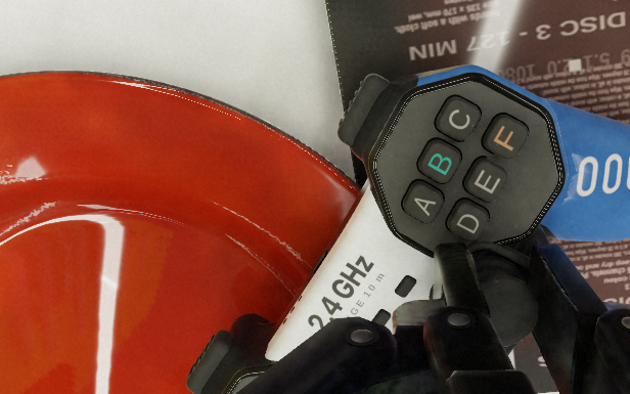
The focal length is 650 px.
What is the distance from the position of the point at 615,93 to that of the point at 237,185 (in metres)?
0.12

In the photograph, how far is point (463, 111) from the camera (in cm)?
15.5

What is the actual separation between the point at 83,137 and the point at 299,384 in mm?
131

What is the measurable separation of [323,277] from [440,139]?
0.05 metres

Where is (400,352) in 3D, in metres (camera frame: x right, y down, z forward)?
(0.016, 0.028, 0.119)

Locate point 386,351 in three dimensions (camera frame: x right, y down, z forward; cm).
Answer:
(1.2, 2.6, 11.1)

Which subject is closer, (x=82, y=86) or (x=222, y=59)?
(x=82, y=86)

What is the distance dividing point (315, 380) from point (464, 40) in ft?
0.40

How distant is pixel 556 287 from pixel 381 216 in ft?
0.16

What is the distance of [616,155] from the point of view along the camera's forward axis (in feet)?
0.55

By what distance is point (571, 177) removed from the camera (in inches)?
6.43

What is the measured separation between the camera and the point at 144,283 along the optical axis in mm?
233

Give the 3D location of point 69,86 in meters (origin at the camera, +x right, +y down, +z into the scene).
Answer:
(-0.072, -0.032, 0.192)

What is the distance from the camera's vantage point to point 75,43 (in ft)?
0.70

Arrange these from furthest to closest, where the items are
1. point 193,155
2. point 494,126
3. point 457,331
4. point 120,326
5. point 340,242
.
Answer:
point 120,326 → point 193,155 → point 340,242 → point 494,126 → point 457,331

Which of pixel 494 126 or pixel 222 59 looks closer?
pixel 494 126

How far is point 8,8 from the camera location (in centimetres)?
21.2

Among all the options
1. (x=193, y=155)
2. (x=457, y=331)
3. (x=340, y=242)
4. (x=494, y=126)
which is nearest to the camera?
(x=457, y=331)

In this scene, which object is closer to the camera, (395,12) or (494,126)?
(494,126)

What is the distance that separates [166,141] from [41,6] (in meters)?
0.06

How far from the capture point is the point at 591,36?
0.18 metres

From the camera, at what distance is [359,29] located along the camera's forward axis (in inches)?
7.41

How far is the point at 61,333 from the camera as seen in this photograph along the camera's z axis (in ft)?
0.79
